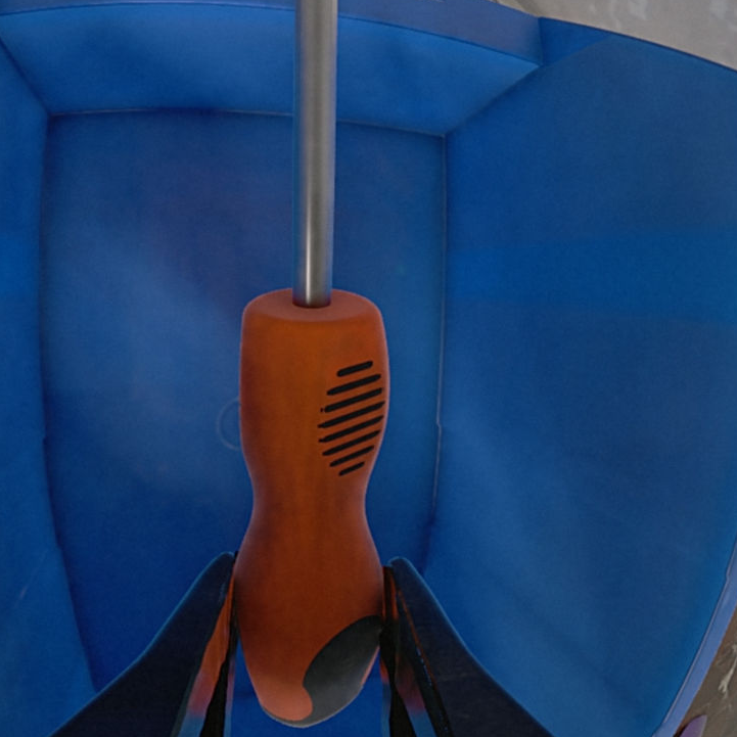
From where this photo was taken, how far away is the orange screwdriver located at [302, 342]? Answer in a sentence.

The distance from the camera to the orange screwdriver located at [302, 342] comes out to 2.3 in.

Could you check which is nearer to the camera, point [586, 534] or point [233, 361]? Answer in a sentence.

When point [586, 534] and point [233, 361] are compared by distance to the camera, the closer is point [586, 534].

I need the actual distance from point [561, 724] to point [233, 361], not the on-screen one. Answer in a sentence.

distance from point [561, 724] to point [233, 361] is roughly 5.2 in

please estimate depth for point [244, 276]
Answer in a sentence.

By my estimate, point [244, 276] is 5.4 in from the camera.

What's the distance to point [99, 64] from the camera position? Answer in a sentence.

Point [99, 64] is at a depth of 3.6 in.

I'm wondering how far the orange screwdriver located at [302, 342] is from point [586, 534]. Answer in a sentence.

Point [586, 534] and the orange screwdriver located at [302, 342] sit about 3.2 in from each other.

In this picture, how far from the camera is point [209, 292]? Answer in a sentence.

In camera coordinates, point [209, 292] has a depth of 5.3 in.

